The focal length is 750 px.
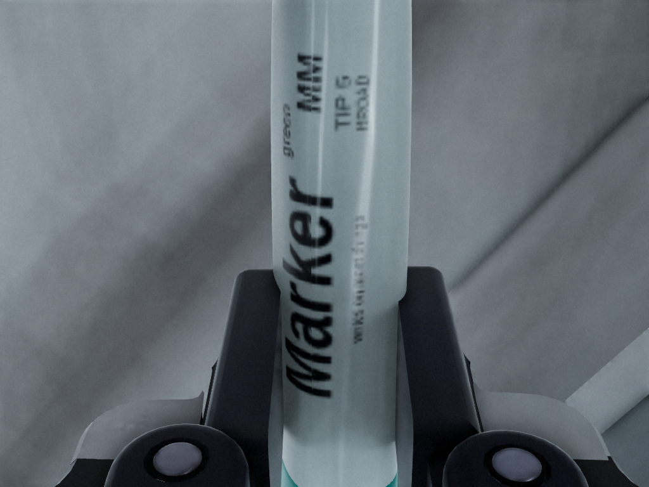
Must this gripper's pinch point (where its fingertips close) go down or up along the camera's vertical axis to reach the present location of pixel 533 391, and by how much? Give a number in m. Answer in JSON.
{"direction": "down", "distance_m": 0.019}

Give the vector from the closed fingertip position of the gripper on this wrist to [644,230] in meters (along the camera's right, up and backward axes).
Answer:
(0.070, 0.016, -0.059)

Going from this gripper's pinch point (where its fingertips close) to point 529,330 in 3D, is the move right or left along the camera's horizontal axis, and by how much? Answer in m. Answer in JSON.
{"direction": "right", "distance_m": 0.047}

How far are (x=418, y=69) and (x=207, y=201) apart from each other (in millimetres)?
73

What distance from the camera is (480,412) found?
79 millimetres

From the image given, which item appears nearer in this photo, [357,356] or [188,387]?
[357,356]

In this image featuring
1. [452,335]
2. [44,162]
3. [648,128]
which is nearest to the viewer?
[452,335]

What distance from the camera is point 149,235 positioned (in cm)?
23.0

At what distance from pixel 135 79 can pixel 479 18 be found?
0.097 meters

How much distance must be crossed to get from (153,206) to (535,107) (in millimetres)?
116

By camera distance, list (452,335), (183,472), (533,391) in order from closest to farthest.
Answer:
(183,472) → (452,335) → (533,391)

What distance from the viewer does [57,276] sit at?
23.5 centimetres

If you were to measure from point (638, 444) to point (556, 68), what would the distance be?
10.9 cm

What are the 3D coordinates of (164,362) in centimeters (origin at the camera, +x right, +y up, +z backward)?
(-5.2, -3.9, -24.5)

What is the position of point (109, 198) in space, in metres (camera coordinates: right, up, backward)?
(-0.064, 0.013, -0.226)

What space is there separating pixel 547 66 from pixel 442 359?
14.9 cm

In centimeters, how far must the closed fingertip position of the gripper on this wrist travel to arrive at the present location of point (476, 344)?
9.7

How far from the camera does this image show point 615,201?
18.8 cm

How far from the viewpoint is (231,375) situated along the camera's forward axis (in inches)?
3.16

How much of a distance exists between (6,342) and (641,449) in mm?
192

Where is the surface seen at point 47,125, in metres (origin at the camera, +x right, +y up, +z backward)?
(-0.080, 0.034, -0.218)

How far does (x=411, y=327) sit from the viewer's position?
0.291 feet

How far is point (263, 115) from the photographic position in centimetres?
21.6

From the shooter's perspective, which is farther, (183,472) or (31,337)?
(31,337)

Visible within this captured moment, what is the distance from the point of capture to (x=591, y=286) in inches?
6.76

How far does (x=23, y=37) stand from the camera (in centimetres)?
20.9
